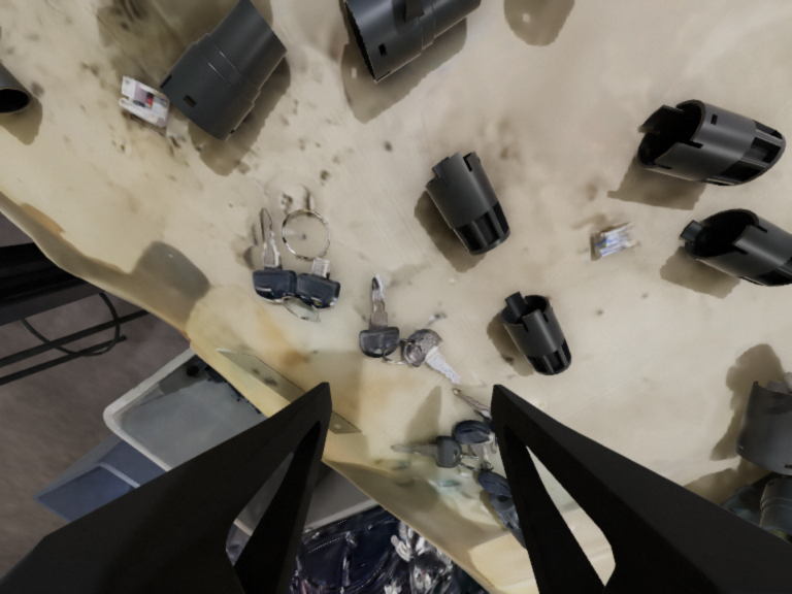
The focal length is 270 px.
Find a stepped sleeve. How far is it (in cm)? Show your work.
Position in the image: (241, 42)
Endpoints: (187, 117), (267, 23)
Size in pixels = sqrt((267 - 187)^2 + (117 - 23)^2) = 123 px
Actual size: about 4.4 cm
Distance from the camera = focal length * actual size / size in pixels = 270 * 4.4 / 123 = 9.7 cm
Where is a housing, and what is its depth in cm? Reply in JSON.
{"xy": [682, 146], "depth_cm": 10.0}
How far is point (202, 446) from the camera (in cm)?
53.7
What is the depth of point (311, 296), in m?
0.145
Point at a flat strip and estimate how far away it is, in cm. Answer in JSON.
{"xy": [271, 381], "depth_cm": 17.2}
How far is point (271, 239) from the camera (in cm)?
13.7
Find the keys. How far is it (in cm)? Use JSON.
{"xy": [326, 292], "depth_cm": 14.4}
